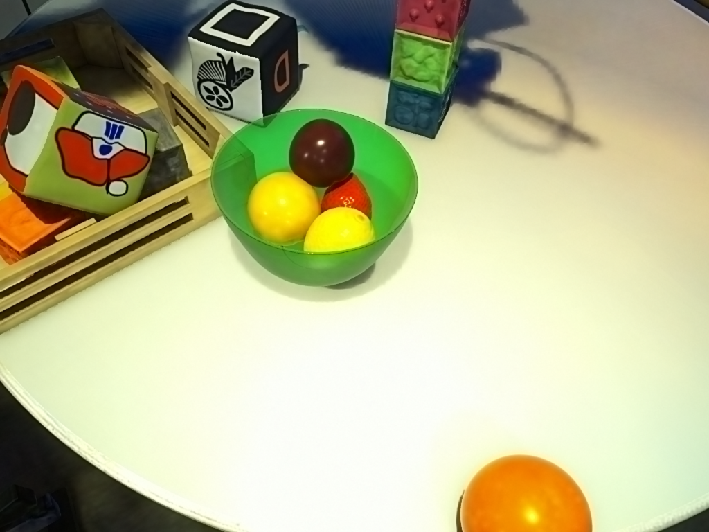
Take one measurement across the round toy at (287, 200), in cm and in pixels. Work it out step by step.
Actual size ≈ 5.7 cm
Endpoints: (263, 238), (301, 178)
Apparent size = √((301 − 263)² + (238 − 178)²) = 71 px
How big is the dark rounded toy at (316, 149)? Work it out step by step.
Actual size ≈ 5.3 cm
Endpoints: (295, 134), (350, 172)
Apparent size = √((350 − 295)² + (172 − 134)²) = 67 px
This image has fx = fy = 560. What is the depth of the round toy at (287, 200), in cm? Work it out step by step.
Distance from the camera = focal length × actual size ÷ apparent size = 560 × 5.7 ÷ 71 = 45.0 cm
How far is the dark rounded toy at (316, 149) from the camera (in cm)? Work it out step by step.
Distance from the camera = focal length × actual size ÷ apparent size = 560 × 5.3 ÷ 67 = 44.3 cm
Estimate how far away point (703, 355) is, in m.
0.442
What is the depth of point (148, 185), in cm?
48.4
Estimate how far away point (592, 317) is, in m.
0.457
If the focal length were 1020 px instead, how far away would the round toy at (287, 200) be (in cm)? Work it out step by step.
Distance from the camera = focal length × actual size ÷ apparent size = 1020 × 5.7 ÷ 71 = 81.9 cm
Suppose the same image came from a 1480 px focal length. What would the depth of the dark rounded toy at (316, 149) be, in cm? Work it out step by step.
Distance from the camera = focal length × actual size ÷ apparent size = 1480 × 5.3 ÷ 67 = 117.1 cm
